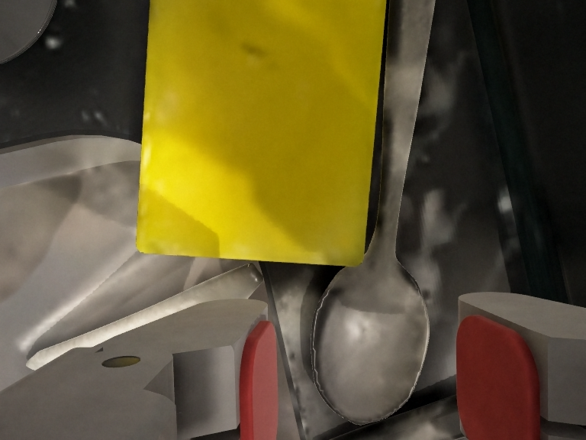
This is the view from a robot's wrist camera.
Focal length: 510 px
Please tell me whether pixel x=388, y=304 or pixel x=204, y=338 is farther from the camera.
Pixel x=388, y=304

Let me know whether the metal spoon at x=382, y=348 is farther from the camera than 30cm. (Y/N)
N

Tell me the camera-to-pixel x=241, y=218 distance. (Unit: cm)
16.5cm

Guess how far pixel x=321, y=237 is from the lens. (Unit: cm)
16.5cm

